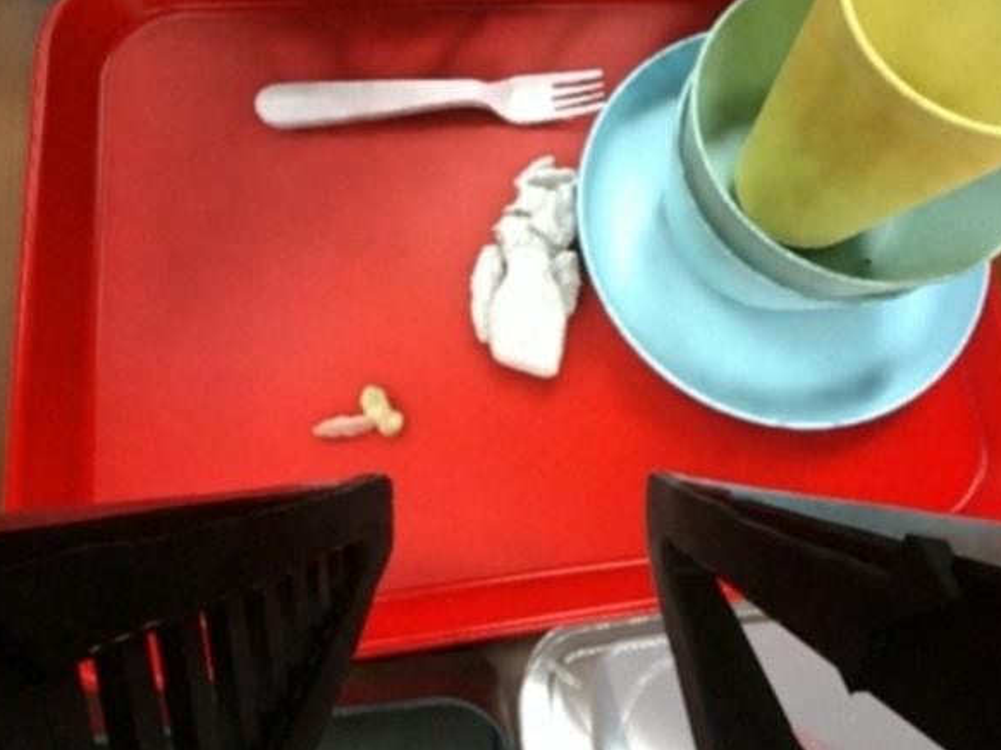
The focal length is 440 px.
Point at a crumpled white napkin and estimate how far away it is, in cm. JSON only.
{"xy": [537, 305], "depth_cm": 17.3}
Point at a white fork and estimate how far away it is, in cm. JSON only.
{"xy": [293, 102], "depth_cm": 20.0}
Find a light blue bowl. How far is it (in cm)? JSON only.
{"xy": [692, 233], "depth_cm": 17.0}
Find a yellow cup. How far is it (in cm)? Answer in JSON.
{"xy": [910, 71], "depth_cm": 15.6}
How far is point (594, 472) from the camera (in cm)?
19.1
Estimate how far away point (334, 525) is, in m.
0.059
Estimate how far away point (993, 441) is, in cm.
20.1
